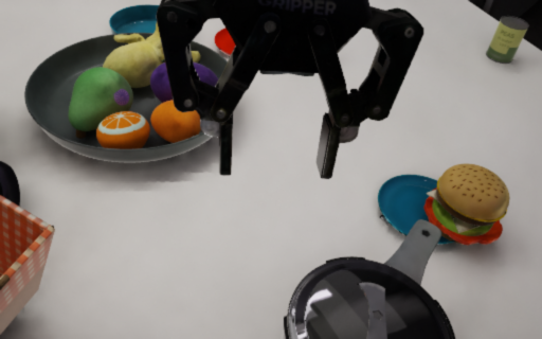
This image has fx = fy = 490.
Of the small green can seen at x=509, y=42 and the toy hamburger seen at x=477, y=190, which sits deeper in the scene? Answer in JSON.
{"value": "small green can"}
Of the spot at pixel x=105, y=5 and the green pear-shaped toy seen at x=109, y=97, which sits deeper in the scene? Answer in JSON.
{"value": "spot at pixel x=105, y=5"}
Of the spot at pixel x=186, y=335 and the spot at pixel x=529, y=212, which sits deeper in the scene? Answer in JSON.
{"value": "spot at pixel x=529, y=212"}
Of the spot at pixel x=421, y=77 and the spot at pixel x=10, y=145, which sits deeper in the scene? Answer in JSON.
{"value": "spot at pixel x=421, y=77"}
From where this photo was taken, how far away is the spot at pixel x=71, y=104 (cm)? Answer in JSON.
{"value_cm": 54.6}
